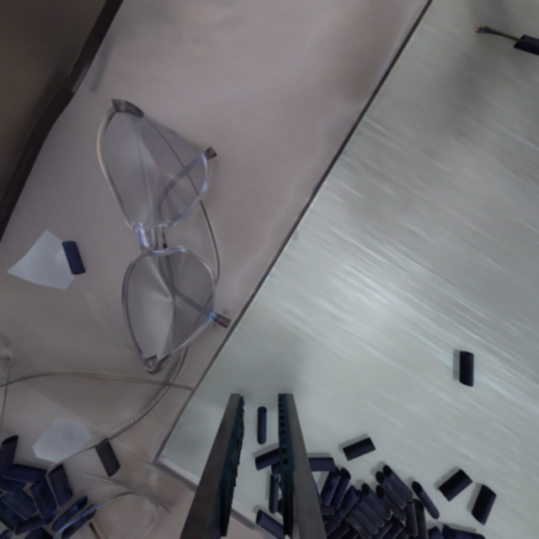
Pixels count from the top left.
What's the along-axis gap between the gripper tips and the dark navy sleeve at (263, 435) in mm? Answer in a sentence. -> In the pointing direction, the distance still to close between the jaws and the dark navy sleeve at (263, 435) is 8 mm.
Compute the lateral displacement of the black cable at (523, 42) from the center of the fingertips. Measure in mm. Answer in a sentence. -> Lining my fingers up with the black cable at (523, 42) takes a sideways move of 171 mm right.
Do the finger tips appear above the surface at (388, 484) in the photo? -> Yes.
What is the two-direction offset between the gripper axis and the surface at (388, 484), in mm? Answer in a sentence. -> In the gripper's own frame, pointing the fingers straight at the surface at (388, 484) calls for a shift of 82 mm right and 52 mm down.
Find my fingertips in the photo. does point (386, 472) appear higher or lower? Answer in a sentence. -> Point (386, 472) is lower in the photo.
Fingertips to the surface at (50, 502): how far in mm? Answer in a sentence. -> The surface at (50, 502) is located 153 mm from the end effector's fingertips.
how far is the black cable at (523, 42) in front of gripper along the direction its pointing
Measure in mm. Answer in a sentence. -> The forward distance from the fingertips along the gripper's axis to the black cable at (523, 42) is 6 mm.
